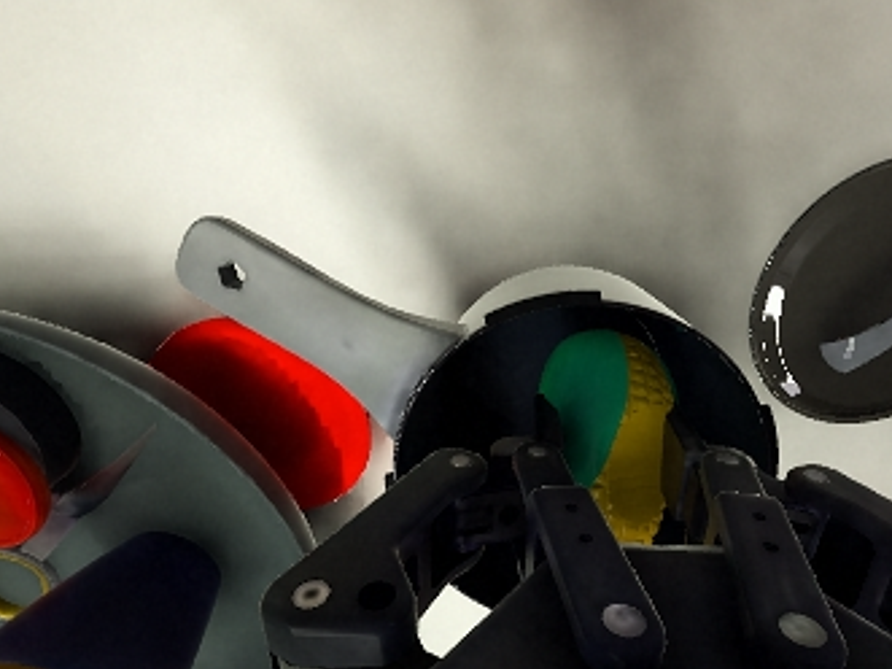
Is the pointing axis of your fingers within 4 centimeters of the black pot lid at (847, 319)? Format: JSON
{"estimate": false}
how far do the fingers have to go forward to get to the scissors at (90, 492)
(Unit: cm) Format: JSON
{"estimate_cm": 4.7}
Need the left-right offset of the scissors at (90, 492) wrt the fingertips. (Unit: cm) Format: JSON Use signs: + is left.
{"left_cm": 22.4}
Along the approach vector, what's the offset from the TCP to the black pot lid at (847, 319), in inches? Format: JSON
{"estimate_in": 2.2}
